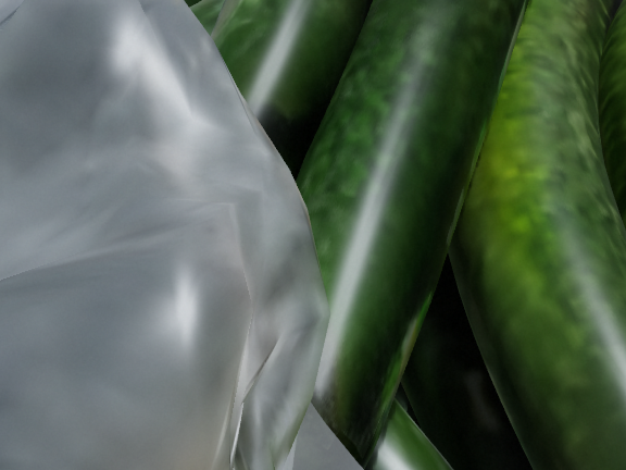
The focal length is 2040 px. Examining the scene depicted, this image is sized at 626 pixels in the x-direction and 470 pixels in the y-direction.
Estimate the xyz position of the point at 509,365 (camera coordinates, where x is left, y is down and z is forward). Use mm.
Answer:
(-43, 28, 445)

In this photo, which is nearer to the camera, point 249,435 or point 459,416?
point 249,435

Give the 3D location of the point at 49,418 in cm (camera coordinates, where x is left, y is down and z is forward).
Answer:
(4.5, 3.1, 34.5)

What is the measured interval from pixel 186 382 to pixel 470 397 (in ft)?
0.44

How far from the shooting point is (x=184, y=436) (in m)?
0.34

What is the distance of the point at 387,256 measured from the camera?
0.43 m

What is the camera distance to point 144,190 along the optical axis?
0.38 metres

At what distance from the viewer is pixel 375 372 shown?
41.4cm

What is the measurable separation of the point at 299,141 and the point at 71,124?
0.07 meters

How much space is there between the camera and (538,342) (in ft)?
1.44

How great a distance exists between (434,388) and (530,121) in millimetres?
69

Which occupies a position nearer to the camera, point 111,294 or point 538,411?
point 111,294

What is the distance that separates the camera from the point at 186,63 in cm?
41.1

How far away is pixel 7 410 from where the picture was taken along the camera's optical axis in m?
0.35

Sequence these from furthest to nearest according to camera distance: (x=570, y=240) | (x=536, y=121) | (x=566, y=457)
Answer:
(x=536, y=121) → (x=570, y=240) → (x=566, y=457)

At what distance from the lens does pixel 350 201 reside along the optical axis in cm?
43.6

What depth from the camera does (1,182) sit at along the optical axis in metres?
0.39

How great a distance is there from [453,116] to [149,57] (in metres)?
0.09

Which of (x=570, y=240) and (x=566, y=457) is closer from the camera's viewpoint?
(x=566, y=457)

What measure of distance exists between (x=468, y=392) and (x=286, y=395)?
0.10 meters

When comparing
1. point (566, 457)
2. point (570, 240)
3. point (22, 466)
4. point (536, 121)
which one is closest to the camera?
point (22, 466)

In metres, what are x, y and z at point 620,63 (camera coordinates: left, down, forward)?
(-0.080, -0.045, 0.534)
